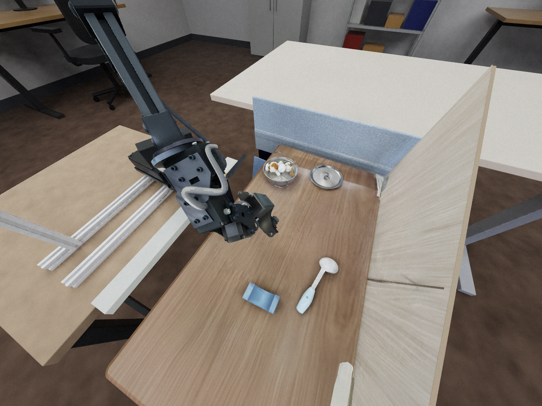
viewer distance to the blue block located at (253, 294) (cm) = 31
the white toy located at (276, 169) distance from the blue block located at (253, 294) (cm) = 33
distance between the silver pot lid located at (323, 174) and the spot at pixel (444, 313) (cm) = 39
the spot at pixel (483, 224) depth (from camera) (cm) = 95
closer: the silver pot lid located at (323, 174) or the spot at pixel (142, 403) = spot at pixel (142, 403)
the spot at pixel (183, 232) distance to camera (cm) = 114
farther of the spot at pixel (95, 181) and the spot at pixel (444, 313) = spot at pixel (95, 181)
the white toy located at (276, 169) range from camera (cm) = 50
